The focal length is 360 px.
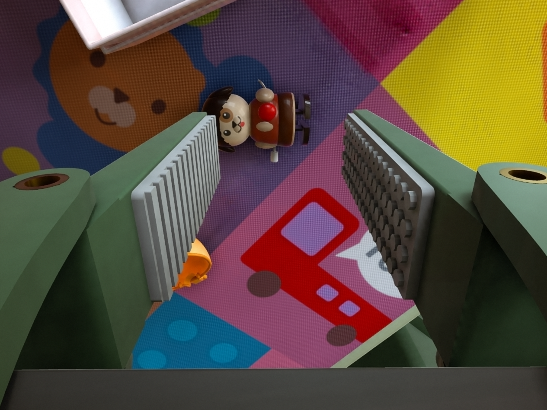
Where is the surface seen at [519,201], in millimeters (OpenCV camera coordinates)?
(26, 0, 38)

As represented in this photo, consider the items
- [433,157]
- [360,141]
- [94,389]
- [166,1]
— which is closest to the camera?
[94,389]

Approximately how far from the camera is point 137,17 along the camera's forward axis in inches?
7.21

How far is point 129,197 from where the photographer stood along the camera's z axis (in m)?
0.056

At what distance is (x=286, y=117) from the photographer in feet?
0.630

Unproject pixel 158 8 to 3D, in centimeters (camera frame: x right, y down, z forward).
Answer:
(-5.7, -9.8, 18.2)

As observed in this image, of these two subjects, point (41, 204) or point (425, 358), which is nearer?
point (41, 204)

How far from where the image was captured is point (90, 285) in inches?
1.83

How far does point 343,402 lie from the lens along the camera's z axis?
0.023 metres

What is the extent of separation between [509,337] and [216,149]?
0.094 metres

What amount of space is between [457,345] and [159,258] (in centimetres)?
4.8

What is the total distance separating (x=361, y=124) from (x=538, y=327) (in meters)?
0.066

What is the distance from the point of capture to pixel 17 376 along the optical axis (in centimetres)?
2.5

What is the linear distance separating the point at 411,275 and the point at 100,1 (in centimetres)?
16.3

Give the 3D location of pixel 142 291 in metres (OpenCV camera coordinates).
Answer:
(-0.022, 0.015, 0.062)

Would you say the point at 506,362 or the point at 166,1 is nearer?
the point at 506,362

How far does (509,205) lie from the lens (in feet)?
0.122

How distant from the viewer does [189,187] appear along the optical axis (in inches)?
3.24

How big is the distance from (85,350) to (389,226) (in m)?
0.055

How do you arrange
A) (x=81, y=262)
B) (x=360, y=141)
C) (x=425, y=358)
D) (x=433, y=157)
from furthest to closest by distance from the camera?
(x=425, y=358) → (x=360, y=141) → (x=433, y=157) → (x=81, y=262)

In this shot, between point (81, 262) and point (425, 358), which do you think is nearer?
point (81, 262)

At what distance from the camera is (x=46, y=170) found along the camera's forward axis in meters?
0.050

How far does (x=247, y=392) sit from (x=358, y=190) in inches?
3.31
